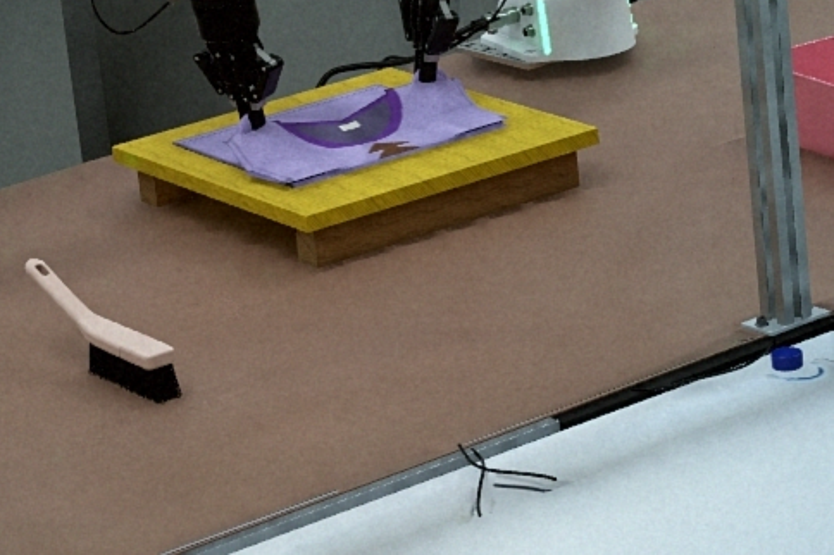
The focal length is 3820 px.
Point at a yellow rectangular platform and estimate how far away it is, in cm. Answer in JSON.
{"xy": [390, 205], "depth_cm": 443.2}
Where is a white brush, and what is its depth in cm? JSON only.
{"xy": [143, 359], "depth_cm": 403.1}
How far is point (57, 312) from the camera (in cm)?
437.2
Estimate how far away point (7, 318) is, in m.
4.375
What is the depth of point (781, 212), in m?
4.006
